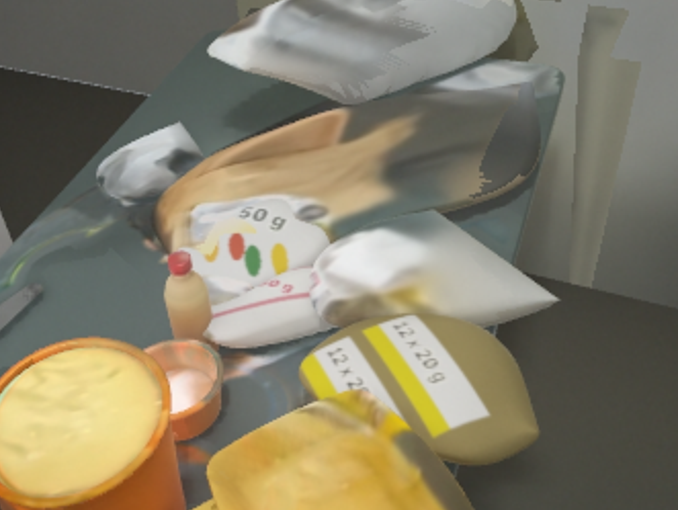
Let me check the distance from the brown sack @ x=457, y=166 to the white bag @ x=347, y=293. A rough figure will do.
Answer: 13 in
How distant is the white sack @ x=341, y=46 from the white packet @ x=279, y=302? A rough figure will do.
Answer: 20 in
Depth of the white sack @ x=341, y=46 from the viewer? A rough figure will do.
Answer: 54 in
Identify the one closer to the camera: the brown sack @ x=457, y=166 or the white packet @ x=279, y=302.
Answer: the white packet
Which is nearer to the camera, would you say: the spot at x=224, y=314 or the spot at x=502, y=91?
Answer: the spot at x=224, y=314
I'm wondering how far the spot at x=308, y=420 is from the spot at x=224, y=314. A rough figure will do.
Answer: 9 in
